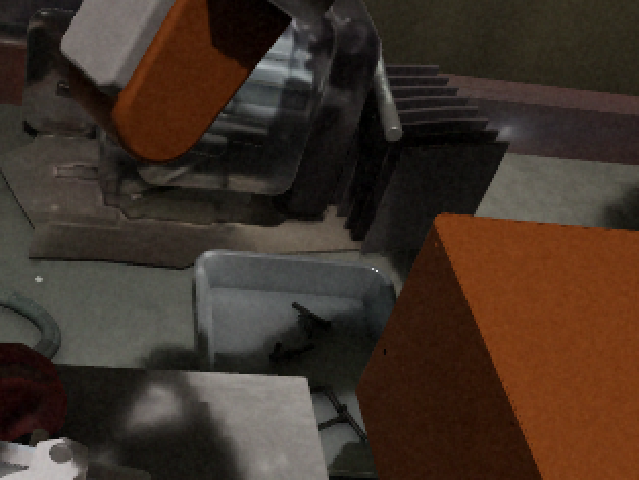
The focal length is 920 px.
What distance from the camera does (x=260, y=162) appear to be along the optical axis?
0.923 m

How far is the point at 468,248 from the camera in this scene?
0.546 m

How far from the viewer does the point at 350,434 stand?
81.7cm

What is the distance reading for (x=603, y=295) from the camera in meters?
0.546

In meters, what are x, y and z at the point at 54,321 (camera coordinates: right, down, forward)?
(-0.244, 0.074, 0.808)

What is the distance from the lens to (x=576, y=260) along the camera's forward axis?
0.565 meters

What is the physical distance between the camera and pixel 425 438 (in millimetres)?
538

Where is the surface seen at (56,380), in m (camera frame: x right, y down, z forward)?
(-0.100, 0.053, 0.331)

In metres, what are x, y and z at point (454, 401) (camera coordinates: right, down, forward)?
(0.070, 0.088, 0.510)

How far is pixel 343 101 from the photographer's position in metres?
0.934

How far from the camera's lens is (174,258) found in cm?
92.9

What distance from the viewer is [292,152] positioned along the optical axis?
3.028 ft
